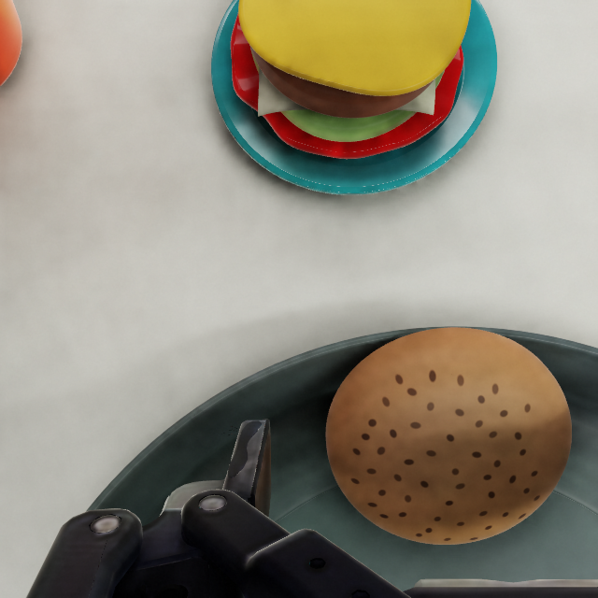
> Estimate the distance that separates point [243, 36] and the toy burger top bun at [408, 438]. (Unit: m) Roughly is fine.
0.14 metres
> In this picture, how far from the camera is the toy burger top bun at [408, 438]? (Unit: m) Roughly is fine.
0.15 metres
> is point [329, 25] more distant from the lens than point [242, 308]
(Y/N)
N
